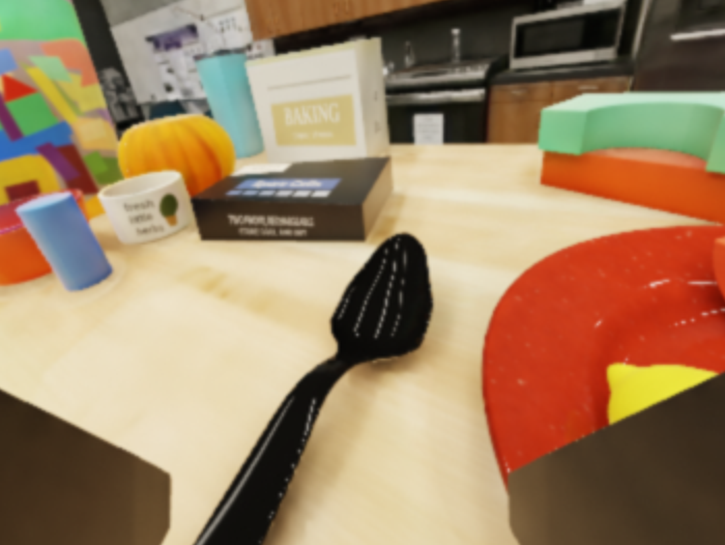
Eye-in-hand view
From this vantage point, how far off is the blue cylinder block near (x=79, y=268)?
286 mm
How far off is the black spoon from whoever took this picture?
194 mm
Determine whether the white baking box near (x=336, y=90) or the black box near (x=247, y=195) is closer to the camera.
the black box
